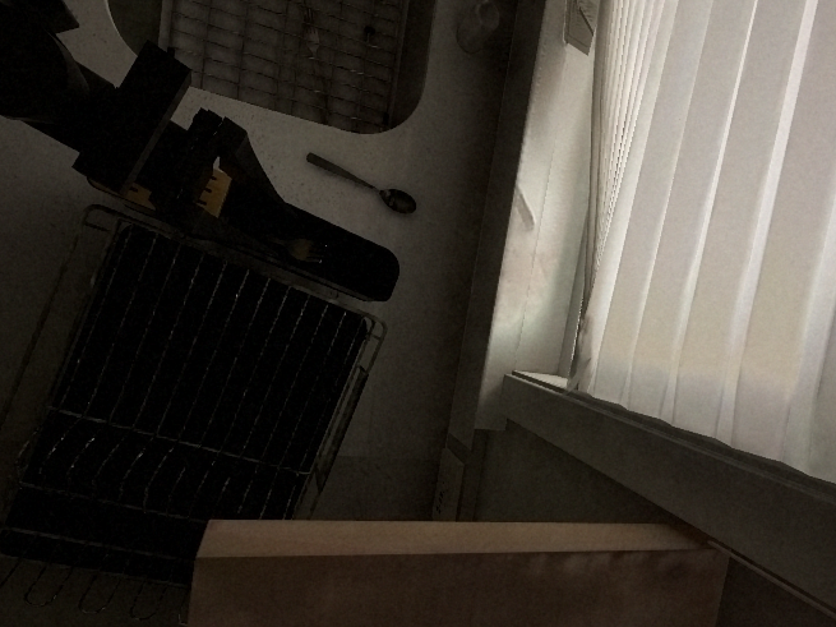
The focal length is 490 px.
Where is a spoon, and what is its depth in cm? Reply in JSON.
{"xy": [397, 198], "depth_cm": 73.4}
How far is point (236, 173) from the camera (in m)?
0.420
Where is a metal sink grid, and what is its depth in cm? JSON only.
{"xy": [170, 51], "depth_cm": 78.8}
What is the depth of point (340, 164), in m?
0.702
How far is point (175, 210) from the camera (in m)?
0.425
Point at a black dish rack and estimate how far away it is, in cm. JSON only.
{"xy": [232, 387], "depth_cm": 64.5}
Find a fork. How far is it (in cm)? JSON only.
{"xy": [296, 247], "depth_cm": 54.1}
